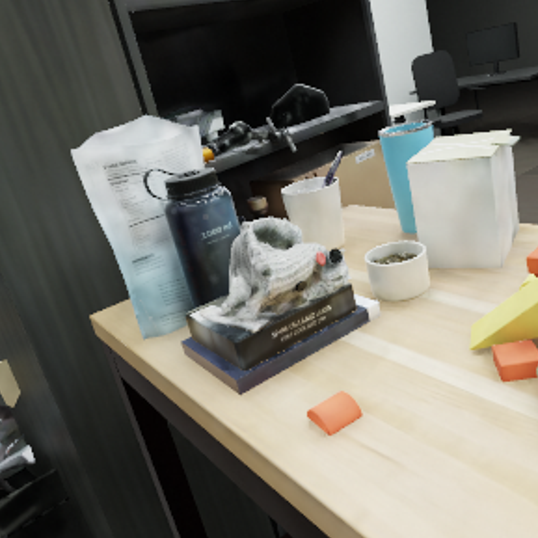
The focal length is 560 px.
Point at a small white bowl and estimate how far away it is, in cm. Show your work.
Location: (395, 259)
Edges: (368, 275), (427, 268)
Apparent size = √((427 - 368)² + (275 - 268)²) = 59 px
Actual size ≈ 7.6 cm
Distance from the camera = focal length · actual size / apparent size = 560 · 7.6 / 59 = 72.1 cm
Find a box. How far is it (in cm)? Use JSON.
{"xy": [477, 229], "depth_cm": 74.8}
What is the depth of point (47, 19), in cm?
105.4
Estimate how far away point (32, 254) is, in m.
1.06
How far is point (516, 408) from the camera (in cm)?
48.2
